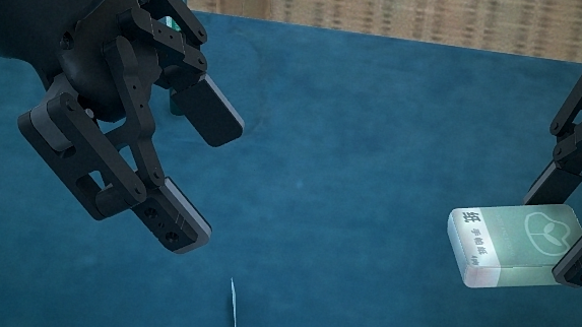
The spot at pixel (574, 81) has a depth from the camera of 41.3 inches.
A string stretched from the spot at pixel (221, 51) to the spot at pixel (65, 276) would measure 11.9 inches.
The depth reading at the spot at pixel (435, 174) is 37.2 inches.
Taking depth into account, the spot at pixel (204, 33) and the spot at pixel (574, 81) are 20.5 inches apart.
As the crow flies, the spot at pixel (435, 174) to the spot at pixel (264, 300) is 7.6 inches.
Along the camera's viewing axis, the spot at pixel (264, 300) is 32.8 inches out.
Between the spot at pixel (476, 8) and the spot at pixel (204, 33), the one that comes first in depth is the spot at pixel (204, 33).
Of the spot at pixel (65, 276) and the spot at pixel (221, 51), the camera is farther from the spot at pixel (221, 51).
